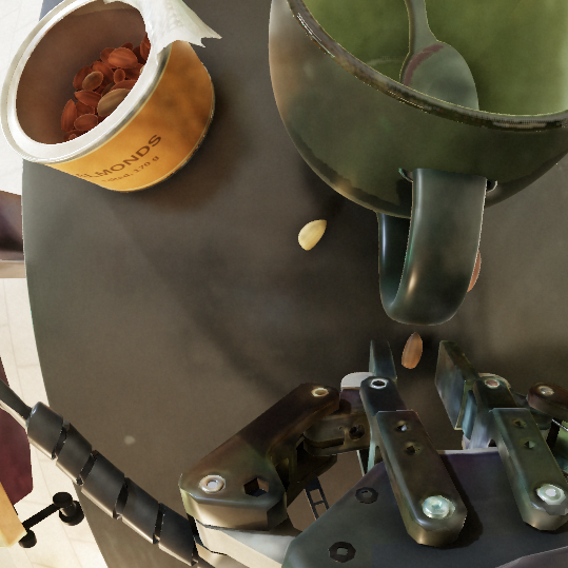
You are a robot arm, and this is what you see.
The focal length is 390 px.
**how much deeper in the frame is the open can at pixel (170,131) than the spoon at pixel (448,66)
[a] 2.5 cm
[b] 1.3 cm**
[a] 2.5 cm

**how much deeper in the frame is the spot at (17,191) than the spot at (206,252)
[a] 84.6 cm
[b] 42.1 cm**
[a] 84.6 cm

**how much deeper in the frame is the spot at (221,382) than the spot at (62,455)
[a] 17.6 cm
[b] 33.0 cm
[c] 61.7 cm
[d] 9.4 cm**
[d] 9.4 cm

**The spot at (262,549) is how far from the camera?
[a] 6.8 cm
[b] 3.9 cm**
[a] 6.8 cm

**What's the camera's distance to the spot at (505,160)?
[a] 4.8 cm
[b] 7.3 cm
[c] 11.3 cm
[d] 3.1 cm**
[b] 7.3 cm

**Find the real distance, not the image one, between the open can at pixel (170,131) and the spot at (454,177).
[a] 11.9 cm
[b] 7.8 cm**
[a] 11.9 cm

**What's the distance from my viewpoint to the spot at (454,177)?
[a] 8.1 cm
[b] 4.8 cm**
[a] 8.1 cm

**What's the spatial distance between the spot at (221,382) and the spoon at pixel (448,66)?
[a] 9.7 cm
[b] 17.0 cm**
[b] 17.0 cm

